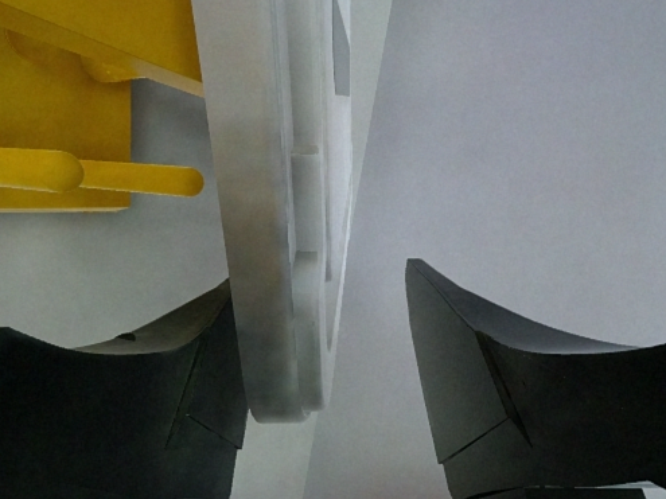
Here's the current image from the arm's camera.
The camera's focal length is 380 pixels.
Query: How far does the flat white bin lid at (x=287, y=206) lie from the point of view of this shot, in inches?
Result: Roughly 3 in
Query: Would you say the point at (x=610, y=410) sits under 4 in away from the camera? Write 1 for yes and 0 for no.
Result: 1
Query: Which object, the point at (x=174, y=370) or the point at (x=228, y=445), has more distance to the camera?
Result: The point at (x=228, y=445)
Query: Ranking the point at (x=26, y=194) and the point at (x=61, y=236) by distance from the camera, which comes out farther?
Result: The point at (x=61, y=236)
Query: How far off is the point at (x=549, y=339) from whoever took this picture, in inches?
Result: Roughly 3 in
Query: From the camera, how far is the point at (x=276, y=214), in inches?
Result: Roughly 3 in
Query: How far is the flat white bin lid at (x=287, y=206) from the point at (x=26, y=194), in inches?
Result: Roughly 4 in
